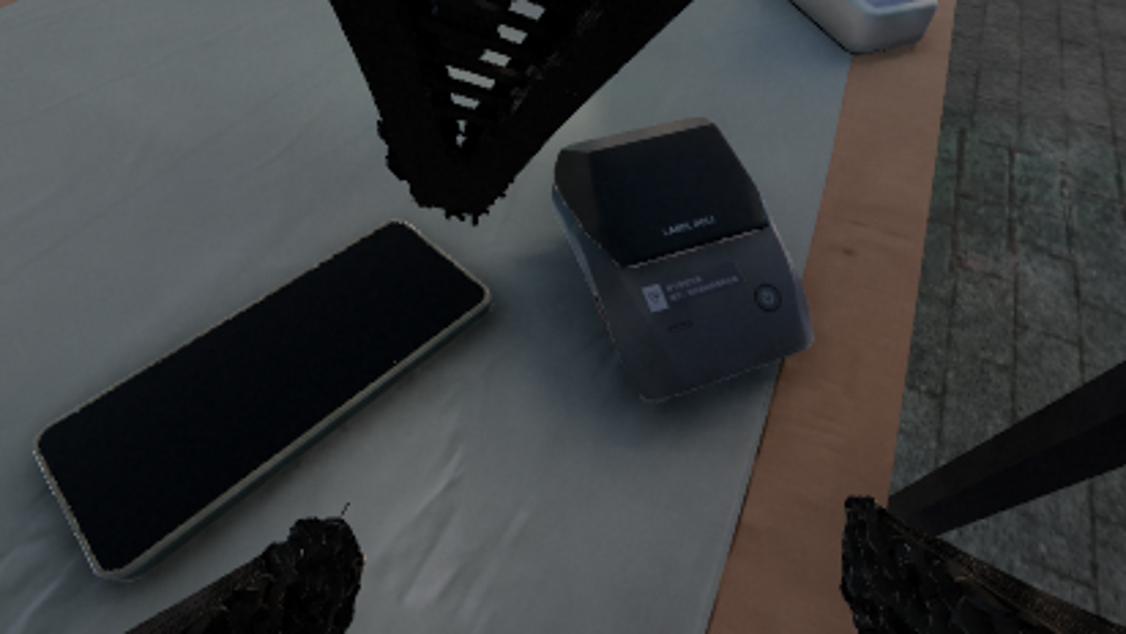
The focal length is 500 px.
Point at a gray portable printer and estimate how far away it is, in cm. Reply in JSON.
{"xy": [676, 282], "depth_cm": 19.8}
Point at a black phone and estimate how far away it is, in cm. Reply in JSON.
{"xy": [318, 329], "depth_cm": 22.0}
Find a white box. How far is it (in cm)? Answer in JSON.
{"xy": [884, 15], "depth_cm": 35.4}
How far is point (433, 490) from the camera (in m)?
0.194
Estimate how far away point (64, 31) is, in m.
0.373
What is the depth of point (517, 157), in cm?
10.4
